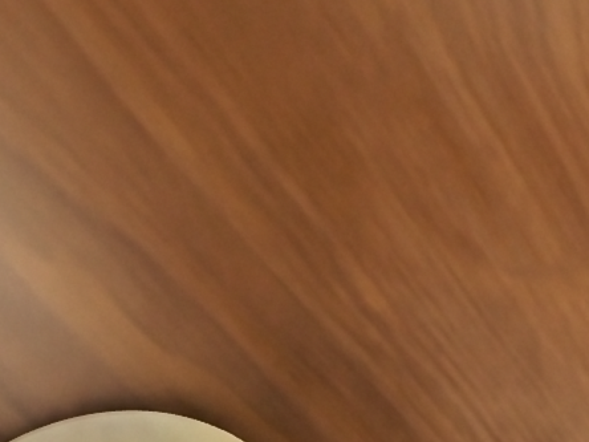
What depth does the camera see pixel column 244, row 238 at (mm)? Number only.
153
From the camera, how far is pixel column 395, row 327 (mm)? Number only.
177
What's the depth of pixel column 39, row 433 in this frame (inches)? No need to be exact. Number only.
5
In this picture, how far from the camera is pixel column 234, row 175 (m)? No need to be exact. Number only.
0.15
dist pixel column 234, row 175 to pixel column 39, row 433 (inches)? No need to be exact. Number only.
3
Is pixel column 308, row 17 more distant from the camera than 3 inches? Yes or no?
Yes.
